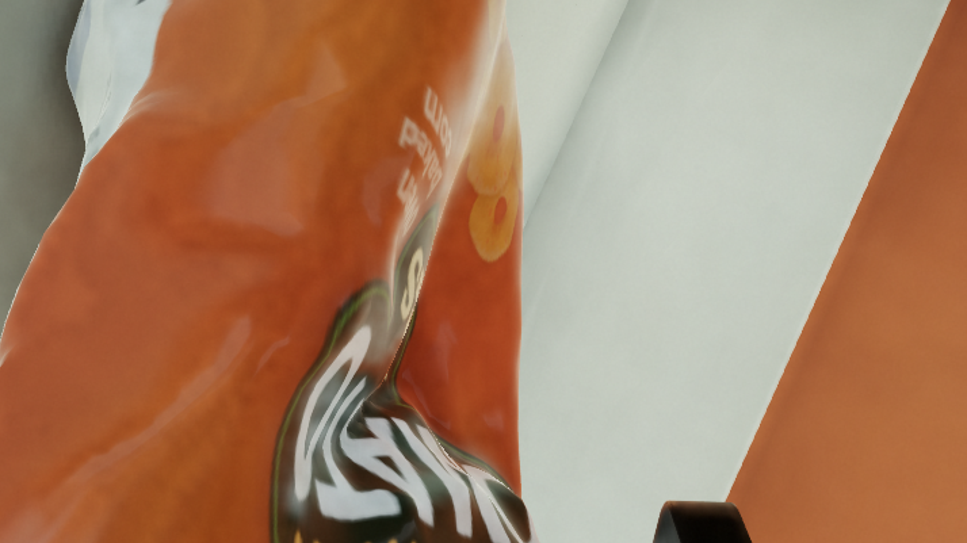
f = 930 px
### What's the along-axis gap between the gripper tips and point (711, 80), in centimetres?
It's 25.2 centimetres.

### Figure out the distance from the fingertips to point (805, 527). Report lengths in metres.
Looks like 0.290 metres.

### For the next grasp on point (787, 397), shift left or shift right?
Going by the photo, right.

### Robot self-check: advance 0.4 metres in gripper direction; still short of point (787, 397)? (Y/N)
N.

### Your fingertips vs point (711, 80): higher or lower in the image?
In the image, the fingertips appear lower than point (711, 80).

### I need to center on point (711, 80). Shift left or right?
The answer is right.

